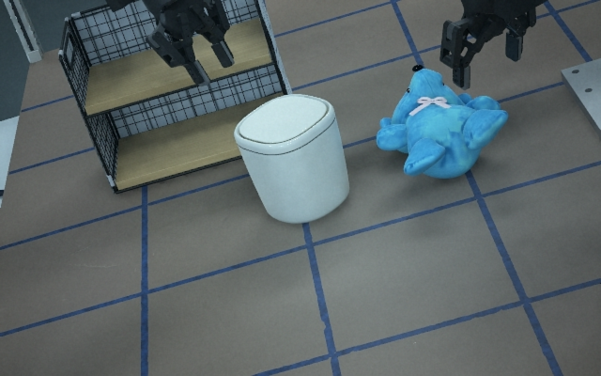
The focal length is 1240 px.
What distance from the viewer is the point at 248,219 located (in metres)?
1.809

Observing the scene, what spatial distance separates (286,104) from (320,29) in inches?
22.11

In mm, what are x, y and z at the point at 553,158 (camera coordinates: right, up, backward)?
(352, 41, -1728)

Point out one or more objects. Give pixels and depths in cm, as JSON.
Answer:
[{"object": "white trash can", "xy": [272, 149], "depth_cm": 168.4}, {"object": "blue plush bear", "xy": [448, 138], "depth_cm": 170.3}]

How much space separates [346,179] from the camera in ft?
5.830

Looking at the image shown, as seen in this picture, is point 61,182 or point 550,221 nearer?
point 550,221

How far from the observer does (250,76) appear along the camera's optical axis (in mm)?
2064

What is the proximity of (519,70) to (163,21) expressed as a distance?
1.949 ft

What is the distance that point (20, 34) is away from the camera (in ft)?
8.243

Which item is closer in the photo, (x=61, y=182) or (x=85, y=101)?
(x=85, y=101)

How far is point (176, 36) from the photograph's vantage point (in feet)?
5.683

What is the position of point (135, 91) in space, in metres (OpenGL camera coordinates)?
(-0.251, 0.146, -1.891)

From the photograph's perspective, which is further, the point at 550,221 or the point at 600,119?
the point at 600,119

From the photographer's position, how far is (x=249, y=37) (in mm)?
1948

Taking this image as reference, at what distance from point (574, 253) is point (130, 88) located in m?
0.739

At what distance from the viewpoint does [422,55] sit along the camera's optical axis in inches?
82.59

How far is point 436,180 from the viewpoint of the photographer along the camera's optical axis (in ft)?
5.775

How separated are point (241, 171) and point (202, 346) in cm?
41.9
